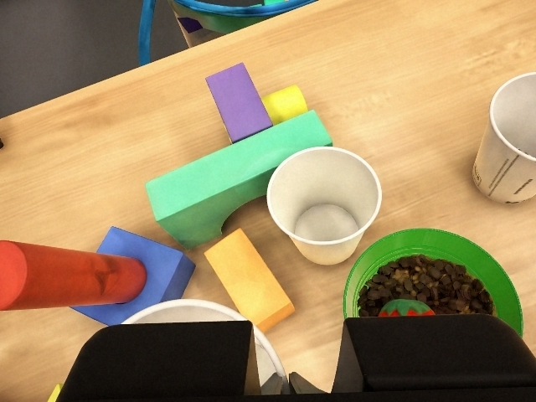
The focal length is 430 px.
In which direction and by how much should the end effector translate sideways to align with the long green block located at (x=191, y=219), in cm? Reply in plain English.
For the fingers to line up with the long green block located at (x=191, y=219), the hand should shift 6.7 cm left.

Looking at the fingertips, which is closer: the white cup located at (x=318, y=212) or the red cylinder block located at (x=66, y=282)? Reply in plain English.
Of the white cup located at (x=318, y=212) and the red cylinder block located at (x=66, y=282), the one closer to the gripper's fingertips is the red cylinder block.

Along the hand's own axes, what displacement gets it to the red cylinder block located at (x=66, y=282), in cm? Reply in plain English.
Using the gripper's own axes, the move from the fingertips to the red cylinder block located at (x=66, y=282) is 12.4 cm left, 3.2 cm down and 9.8 cm forward.

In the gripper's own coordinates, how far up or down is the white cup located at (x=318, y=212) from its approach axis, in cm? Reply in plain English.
For the arm to point straight at the white cup located at (x=318, y=212), its up/down shift in the gripper's frame is 6.0 cm down.

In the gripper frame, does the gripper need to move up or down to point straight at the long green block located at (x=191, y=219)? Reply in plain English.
For pointing at the long green block located at (x=191, y=219), the required vertical shift in the gripper frame is down.

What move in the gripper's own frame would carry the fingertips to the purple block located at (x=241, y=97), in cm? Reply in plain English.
Getting the fingertips onto the purple block located at (x=241, y=97) requires moving 2.6 cm left, 3.6 cm up and 26.2 cm forward.

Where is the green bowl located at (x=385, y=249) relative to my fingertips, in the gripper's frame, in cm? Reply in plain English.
The fingertips will meet the green bowl located at (x=385, y=249) after a gripper-frame move of 8.8 cm right, 6.3 cm down and 17.6 cm forward.

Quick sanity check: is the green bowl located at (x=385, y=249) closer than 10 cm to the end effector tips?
no

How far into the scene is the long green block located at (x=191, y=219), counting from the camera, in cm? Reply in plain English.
The depth of the long green block located at (x=191, y=219) is 35.5 cm.

